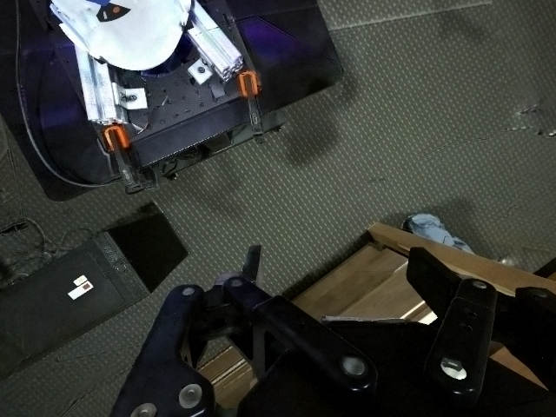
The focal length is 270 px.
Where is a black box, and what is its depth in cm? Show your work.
Pixel: (102, 284)
Edge pixels: (58, 258), (98, 325)
Size in pixels = √((98 − 58)² + (325 − 258)²) = 78 px
True size ≈ 23.2 cm
Depth = focal length × true size / size in pixels = 270 × 23.2 / 78 = 80.3 cm
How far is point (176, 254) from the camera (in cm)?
113.7
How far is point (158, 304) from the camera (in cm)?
127.6
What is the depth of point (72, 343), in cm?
126.1
